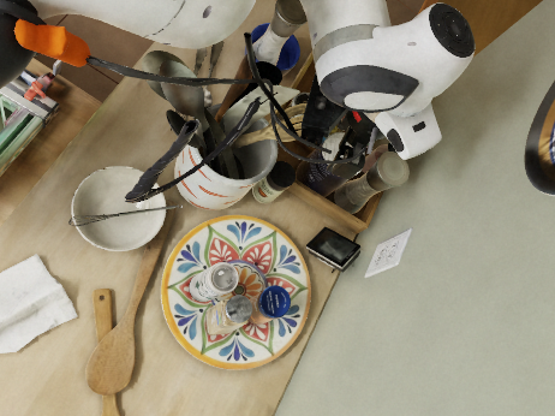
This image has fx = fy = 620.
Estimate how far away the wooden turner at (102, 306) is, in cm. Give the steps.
True size ≈ 7.5 cm
Endpoints: (101, 288), (105, 336)
Size in the image = √((105 - 101)² + (336 - 288)²) = 48 px
Distance from the camera = focal length · true size / size in the image = 620 · 7.5 / 48 = 96.9 cm
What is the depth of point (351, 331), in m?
0.97
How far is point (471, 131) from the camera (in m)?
1.02
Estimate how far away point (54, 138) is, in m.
1.12
